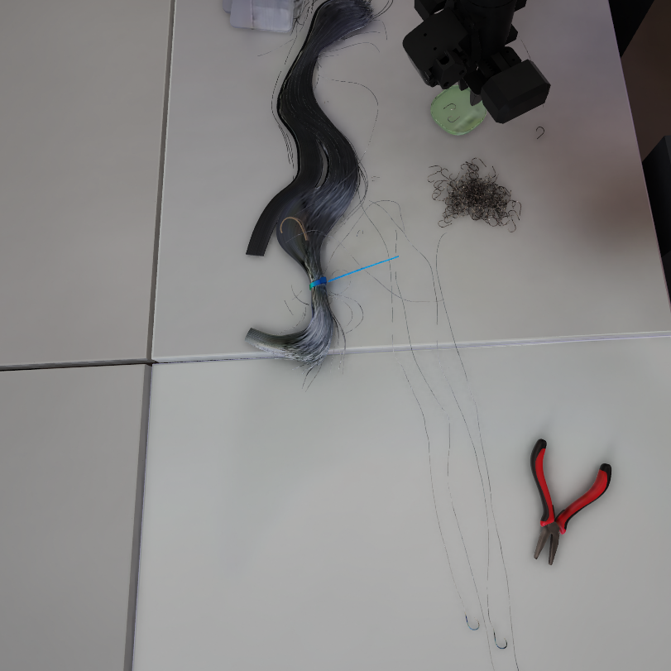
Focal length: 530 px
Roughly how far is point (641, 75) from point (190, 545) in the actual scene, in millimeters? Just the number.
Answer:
1688
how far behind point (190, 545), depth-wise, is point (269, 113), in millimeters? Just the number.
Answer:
110
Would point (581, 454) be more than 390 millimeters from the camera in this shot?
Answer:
yes
